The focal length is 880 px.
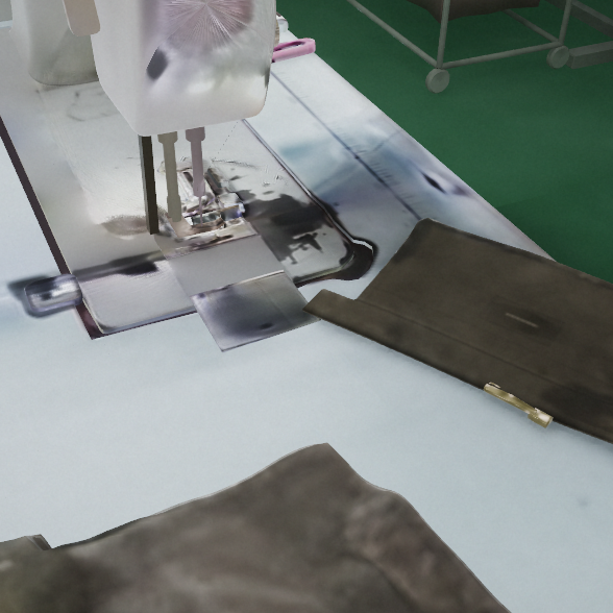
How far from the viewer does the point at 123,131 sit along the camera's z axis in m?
0.697

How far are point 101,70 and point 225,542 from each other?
1.148 ft

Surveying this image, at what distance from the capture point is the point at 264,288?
54.5 centimetres

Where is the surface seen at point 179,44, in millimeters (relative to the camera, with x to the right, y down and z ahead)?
(-65, -134, 449)

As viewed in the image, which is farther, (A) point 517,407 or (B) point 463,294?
(B) point 463,294

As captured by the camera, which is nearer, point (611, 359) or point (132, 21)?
point (132, 21)

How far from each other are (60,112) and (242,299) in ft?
0.955

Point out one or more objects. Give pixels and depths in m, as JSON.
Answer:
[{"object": "sewing machine slide plate", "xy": [240, 308], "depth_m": 0.530}, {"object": "brown fabric panel", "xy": [568, 372], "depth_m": 0.483}, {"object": "pink thread snips", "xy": [300, 44], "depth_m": 0.818}]

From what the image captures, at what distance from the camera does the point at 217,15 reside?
449mm

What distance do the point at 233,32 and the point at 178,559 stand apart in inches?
11.95

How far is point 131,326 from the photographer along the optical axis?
0.519 m

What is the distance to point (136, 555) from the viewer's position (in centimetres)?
23.8

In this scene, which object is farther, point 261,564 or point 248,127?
point 248,127

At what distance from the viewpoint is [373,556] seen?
0.847ft

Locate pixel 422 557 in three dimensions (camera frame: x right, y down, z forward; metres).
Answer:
(0.033, 0.072, 0.252)

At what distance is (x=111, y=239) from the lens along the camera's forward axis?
583mm

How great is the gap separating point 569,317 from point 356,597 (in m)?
0.316

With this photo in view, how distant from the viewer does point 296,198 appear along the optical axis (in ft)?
2.051
